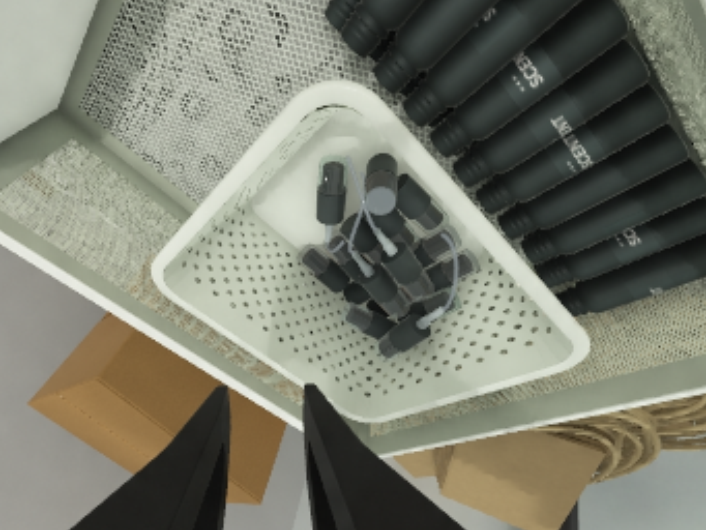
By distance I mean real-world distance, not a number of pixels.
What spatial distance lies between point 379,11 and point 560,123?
97mm

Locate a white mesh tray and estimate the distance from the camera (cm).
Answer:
[9, 87], 18.1 cm

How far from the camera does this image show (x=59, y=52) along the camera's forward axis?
20.6 centimetres

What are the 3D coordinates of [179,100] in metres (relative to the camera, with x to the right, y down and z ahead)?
(-0.118, -0.108, 0.248)

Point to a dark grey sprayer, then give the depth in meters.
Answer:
(369, 278), 0.281 meters

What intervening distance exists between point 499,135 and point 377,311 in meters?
0.161

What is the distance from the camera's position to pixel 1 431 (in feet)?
1.784

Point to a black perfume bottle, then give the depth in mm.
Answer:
[661,276], 248 mm

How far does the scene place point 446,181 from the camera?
0.172 meters

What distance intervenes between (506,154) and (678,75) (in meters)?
0.062

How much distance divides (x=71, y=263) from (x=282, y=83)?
0.167 m

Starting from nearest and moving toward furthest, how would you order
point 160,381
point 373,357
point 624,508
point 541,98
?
point 541,98 → point 373,357 → point 160,381 → point 624,508

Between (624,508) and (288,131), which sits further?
(624,508)

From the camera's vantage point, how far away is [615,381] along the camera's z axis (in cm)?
24.3

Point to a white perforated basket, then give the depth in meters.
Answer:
(334, 121), 0.249 meters

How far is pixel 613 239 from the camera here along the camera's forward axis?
25.2 centimetres

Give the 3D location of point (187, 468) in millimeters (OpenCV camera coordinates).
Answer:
(-28, 34, 59)

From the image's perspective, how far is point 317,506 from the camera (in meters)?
0.085

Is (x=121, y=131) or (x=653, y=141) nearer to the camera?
(x=653, y=141)

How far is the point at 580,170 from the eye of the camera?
222 millimetres

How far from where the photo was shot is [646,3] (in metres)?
0.156
